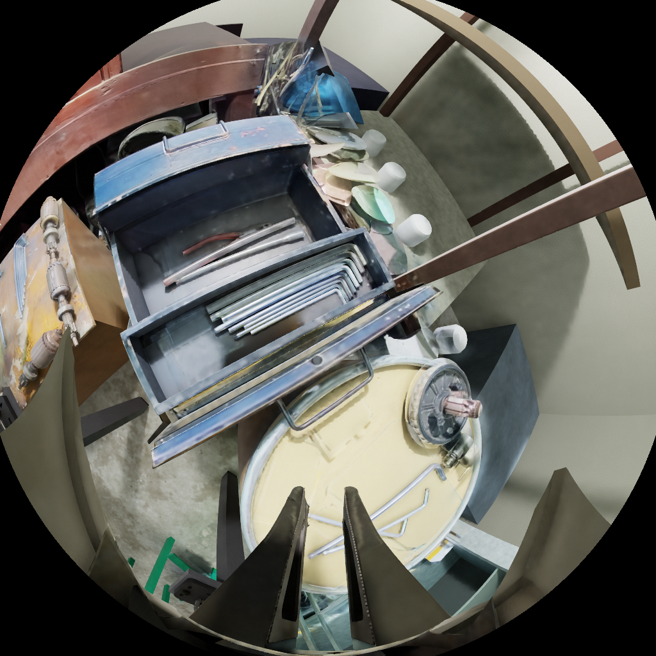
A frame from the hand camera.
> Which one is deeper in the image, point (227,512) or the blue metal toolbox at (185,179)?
Point (227,512)
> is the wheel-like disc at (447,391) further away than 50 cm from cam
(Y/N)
N
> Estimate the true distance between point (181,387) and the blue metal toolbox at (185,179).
28.8 cm
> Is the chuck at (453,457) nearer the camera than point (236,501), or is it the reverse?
The chuck at (453,457)
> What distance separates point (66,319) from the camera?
24.0 cm
